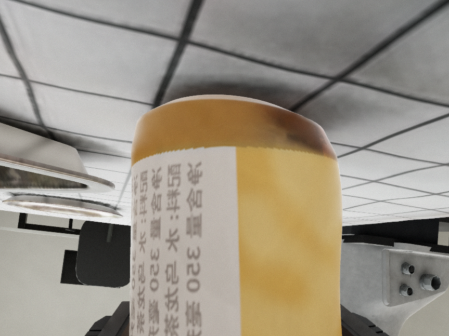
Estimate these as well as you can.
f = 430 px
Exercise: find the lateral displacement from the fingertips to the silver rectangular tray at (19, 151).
3.4 in left
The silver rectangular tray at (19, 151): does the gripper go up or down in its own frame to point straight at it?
up
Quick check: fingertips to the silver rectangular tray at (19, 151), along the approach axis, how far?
1.6 in
